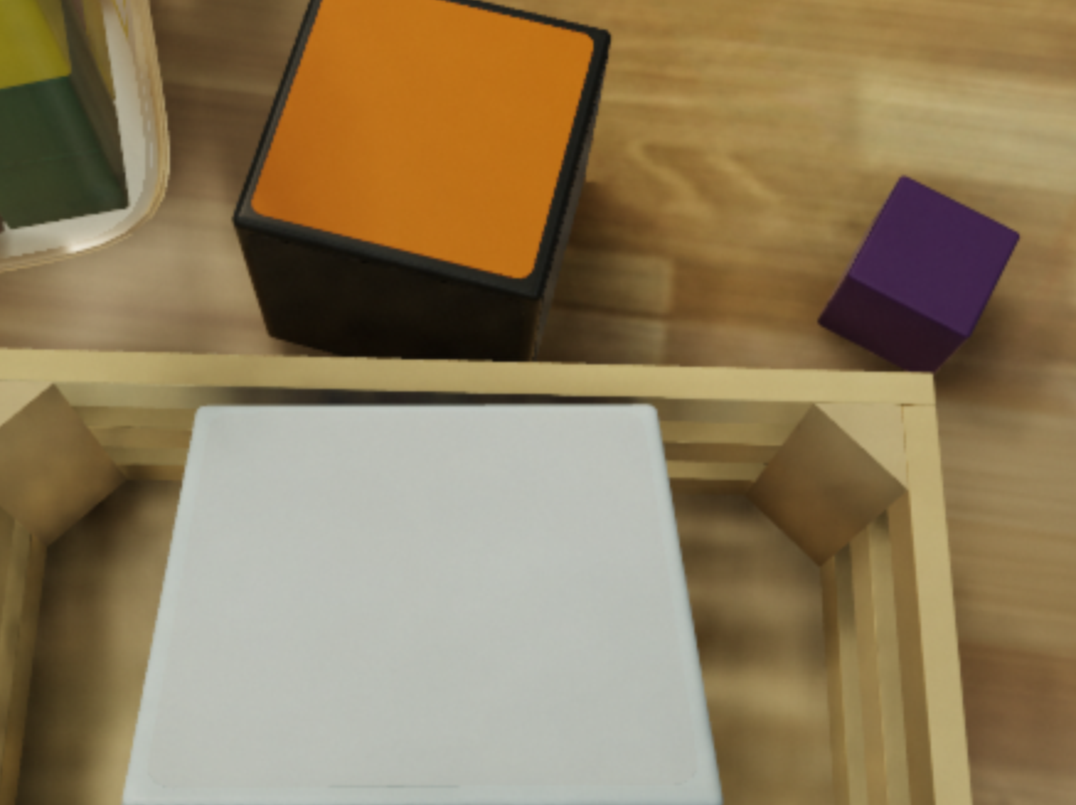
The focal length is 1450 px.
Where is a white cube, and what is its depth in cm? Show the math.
Pixel: (432, 700)
Opposite edges: (133, 740), (711, 737)
Span in the image = √((711 − 133)² + (740 − 737)²) = 578 px
Real span ≈ 7.0 cm
Depth = focal length × real span ÷ span in the image = 1450 × 7.0 ÷ 578 = 17.6 cm
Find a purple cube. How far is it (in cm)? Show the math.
Pixel: (887, 284)
Opposite edges: (879, 356), (957, 202)
Span in the image = √((957 − 879)² + (356 − 202)²) = 173 px
Real span ≈ 3.4 cm
Depth = focal length × real span ÷ span in the image = 1450 × 3.4 ÷ 173 = 28.5 cm
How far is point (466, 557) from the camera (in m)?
0.20
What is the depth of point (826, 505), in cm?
25.3
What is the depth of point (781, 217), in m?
0.30
